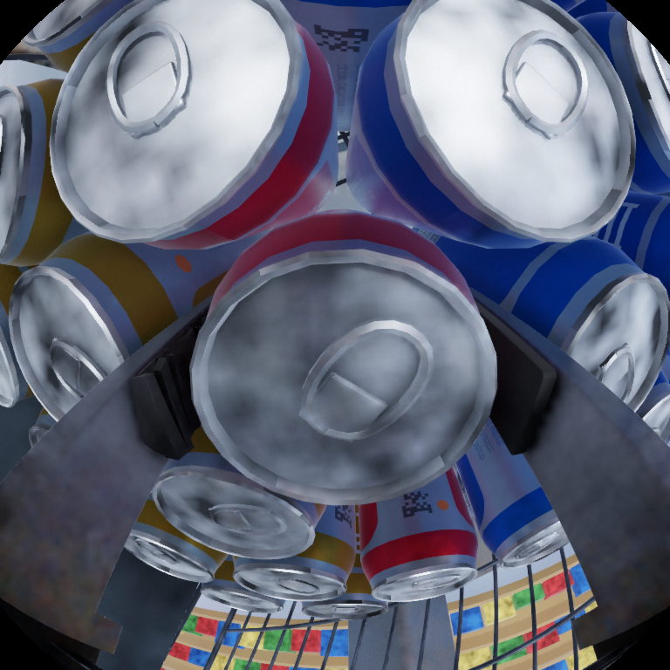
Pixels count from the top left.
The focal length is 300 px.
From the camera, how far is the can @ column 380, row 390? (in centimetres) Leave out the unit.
5.0
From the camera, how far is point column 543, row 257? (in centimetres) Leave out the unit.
6.2
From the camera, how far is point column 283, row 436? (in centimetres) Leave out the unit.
5.5
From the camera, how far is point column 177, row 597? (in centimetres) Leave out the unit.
13.2
